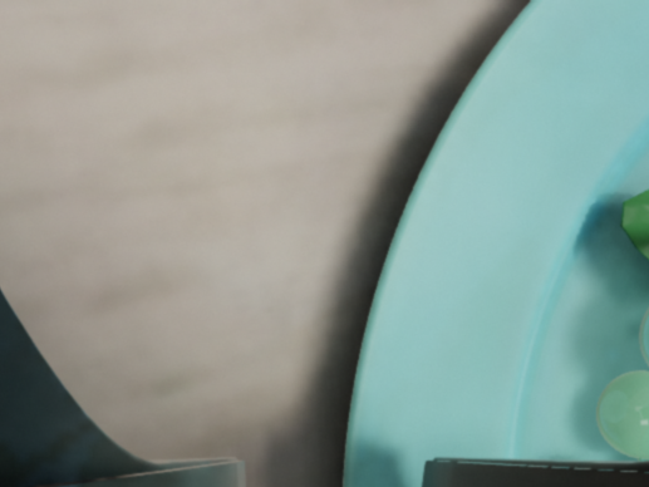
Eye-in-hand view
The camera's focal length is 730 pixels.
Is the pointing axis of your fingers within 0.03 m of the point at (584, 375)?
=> Nope
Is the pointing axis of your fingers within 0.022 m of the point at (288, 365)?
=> Yep
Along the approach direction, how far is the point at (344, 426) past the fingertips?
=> 0.019 m
